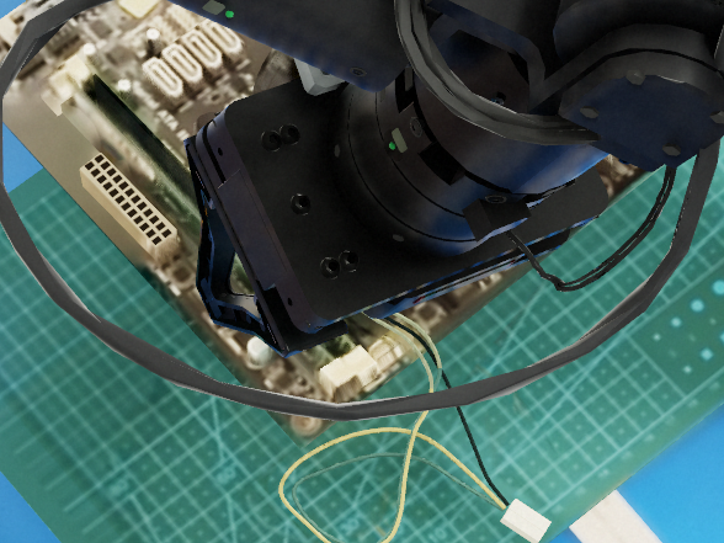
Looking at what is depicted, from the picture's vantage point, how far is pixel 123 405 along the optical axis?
107.2 centimetres

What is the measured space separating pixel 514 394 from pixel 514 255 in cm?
19.1

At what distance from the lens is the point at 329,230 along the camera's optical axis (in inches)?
33.80

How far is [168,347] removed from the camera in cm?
108.2

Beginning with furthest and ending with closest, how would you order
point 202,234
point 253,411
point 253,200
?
1. point 253,411
2. point 202,234
3. point 253,200

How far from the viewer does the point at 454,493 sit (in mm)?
1057

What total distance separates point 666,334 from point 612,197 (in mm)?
52

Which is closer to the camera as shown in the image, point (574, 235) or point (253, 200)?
point (253, 200)

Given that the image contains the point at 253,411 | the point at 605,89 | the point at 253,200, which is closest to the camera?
the point at 605,89

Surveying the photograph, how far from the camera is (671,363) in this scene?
107.7 centimetres

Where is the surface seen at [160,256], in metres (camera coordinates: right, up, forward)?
(-0.068, 0.005, 1.083)

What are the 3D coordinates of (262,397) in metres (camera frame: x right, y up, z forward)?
(-0.024, -0.030, 0.762)

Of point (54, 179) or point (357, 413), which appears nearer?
point (357, 413)

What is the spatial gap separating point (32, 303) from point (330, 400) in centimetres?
11.0

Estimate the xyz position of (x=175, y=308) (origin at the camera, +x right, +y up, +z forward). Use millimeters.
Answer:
(-63, -12, 1079)

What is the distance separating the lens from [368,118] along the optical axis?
841 millimetres

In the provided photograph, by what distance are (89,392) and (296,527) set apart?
86 mm

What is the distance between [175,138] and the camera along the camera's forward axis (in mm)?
1107

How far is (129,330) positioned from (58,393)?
33 mm

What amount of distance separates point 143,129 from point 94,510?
129 millimetres

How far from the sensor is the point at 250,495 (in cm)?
105.8

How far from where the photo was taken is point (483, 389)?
2.482 ft

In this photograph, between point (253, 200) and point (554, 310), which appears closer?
point (253, 200)
